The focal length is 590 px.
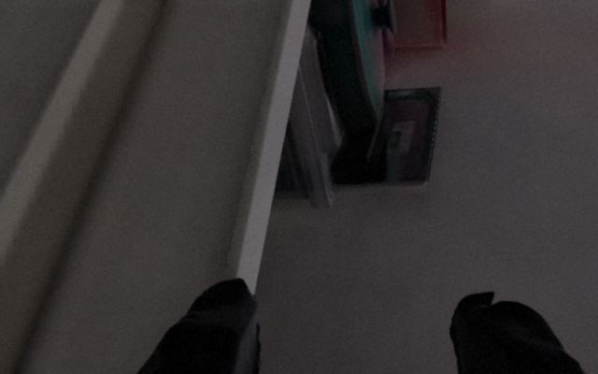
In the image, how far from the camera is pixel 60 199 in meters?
0.162

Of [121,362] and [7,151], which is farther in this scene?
[7,151]

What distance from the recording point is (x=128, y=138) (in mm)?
191

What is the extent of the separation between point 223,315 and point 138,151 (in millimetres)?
117

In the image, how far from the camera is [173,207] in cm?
17.7

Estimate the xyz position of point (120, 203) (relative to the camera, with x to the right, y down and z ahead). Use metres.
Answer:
(-0.054, 0.005, 0.177)

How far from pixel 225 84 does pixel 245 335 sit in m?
0.138

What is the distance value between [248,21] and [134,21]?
0.045m

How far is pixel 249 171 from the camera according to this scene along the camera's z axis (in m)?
0.142

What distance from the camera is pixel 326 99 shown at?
2.679 feet

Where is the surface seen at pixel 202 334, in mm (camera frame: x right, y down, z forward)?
(-12, 19, 75)

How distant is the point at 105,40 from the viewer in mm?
180

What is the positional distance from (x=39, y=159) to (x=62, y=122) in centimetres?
1.4

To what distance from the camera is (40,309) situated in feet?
0.517

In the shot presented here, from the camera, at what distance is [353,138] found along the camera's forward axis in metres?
0.919

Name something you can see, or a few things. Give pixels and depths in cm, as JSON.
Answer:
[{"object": "thin rectangular panel", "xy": [368, 156], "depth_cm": 87.2}, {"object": "pot lid", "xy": [355, 62], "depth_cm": 79.9}]

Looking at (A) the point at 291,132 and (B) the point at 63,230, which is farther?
(A) the point at 291,132

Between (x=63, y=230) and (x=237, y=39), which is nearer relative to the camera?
(x=63, y=230)
